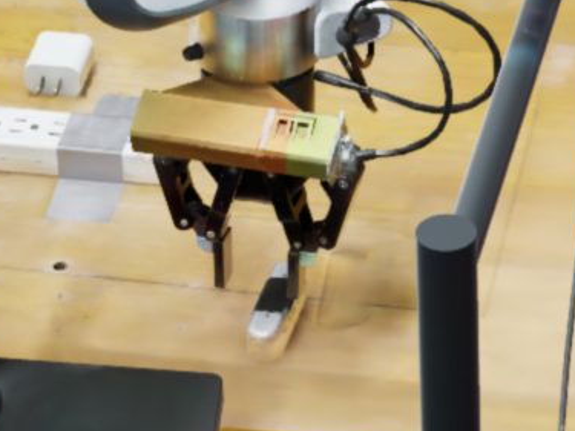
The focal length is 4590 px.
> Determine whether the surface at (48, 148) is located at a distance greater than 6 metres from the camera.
no
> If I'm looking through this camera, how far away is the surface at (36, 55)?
about 3.31 metres
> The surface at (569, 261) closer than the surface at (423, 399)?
no
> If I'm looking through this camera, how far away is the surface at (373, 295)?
about 3.12 metres
